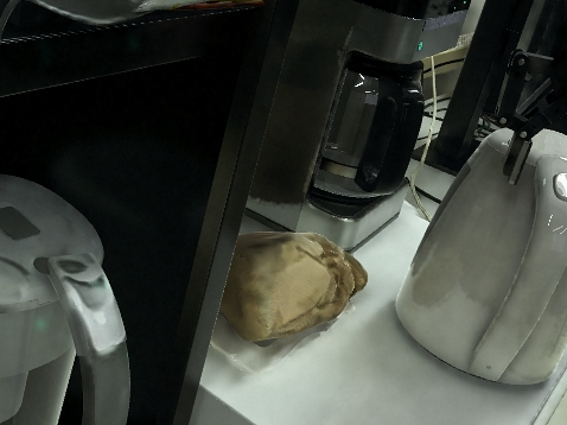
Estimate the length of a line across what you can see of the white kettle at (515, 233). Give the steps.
Real span ≈ 23.1 cm
Endpoints: (461, 371), (557, 131)
Span in pixels = √((557 - 461)² + (371 - 131)²) = 258 px
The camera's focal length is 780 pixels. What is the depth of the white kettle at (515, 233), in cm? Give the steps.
Distance from the camera = focal length × real span / span in pixels = 780 × 23.1 / 258 = 69.8 cm
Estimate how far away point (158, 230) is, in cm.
58.5
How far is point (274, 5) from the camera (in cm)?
45.6
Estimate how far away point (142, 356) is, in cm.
62.3
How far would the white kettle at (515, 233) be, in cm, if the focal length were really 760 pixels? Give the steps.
Distance from the camera = focal length × real span / span in pixels = 760 × 23.1 / 258 = 68.0 cm
